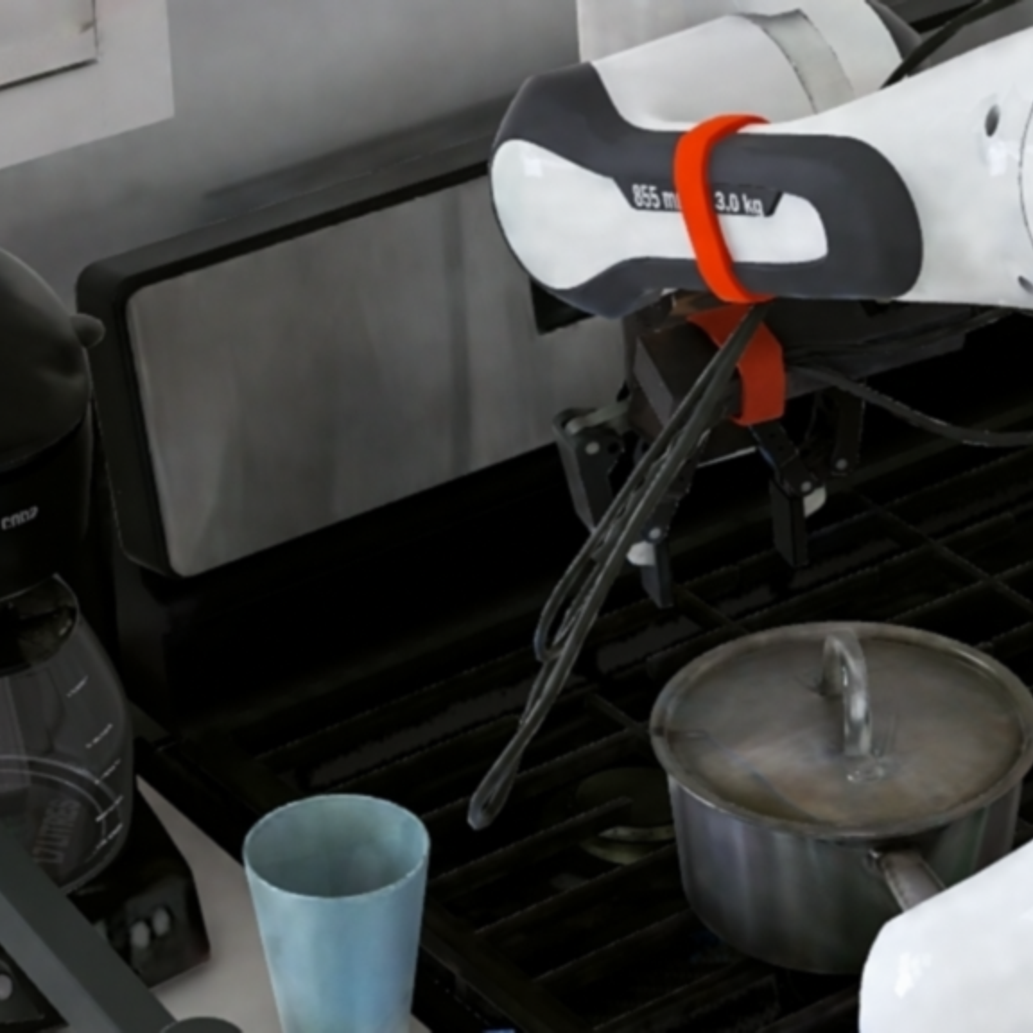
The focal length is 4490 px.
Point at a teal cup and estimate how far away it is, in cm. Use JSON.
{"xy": [327, 928], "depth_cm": 211.5}
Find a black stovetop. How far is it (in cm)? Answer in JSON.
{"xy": [913, 506], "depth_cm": 262.5}
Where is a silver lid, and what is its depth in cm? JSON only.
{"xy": [793, 754], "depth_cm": 220.3}
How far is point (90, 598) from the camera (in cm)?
229.9
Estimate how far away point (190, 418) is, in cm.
235.8
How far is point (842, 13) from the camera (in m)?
1.783
